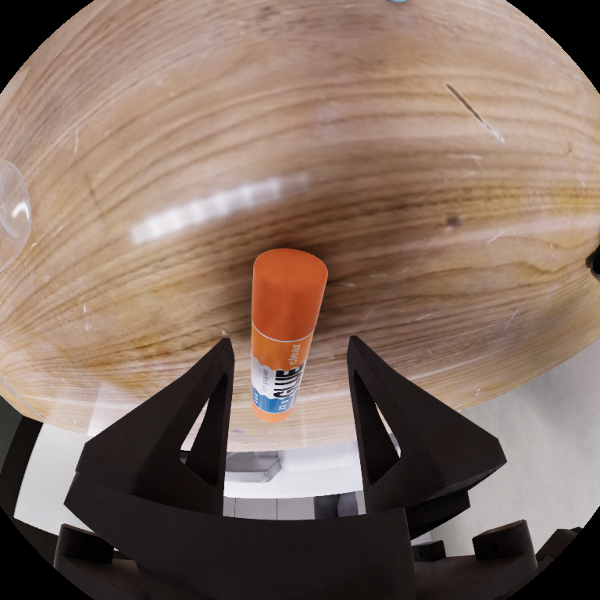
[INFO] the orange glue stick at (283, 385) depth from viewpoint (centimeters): 11.2
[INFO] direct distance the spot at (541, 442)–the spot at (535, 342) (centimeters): 82.9
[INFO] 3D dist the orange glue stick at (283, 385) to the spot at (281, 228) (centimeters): 7.0
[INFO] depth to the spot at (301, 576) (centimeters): 2.2
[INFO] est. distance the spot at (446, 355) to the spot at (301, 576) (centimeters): 16.5
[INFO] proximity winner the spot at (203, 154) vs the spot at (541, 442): spot at (203, 154)
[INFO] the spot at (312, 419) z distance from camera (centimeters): 19.3
